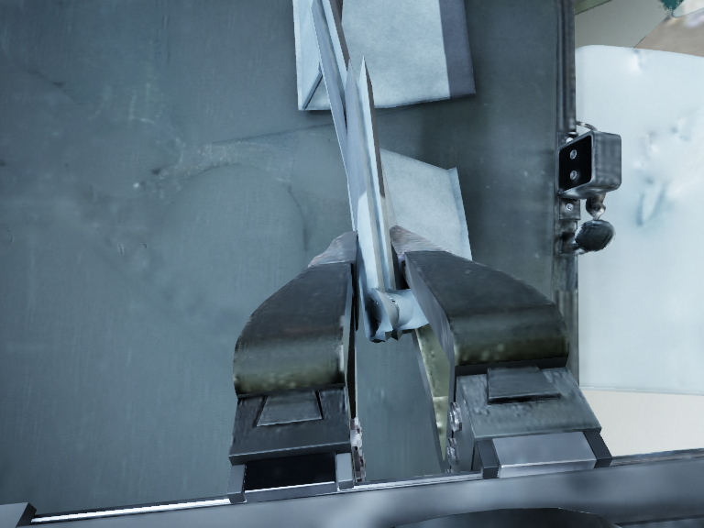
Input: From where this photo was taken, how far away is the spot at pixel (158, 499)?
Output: Approx. 0.355 m.
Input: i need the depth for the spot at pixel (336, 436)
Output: Approx. 0.069 m.
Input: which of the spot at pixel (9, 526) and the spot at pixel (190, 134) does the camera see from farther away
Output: The spot at pixel (190, 134).
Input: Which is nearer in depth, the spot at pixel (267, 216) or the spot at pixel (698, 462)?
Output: The spot at pixel (698, 462).
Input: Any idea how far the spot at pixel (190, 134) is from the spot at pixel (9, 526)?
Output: Approx. 0.378 m.
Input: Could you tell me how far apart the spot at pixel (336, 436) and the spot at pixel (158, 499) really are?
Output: Approx. 0.367 m.
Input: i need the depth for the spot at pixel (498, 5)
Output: Approx. 0.407 m.
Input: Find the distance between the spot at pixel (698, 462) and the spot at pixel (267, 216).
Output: Approx. 0.352 m.
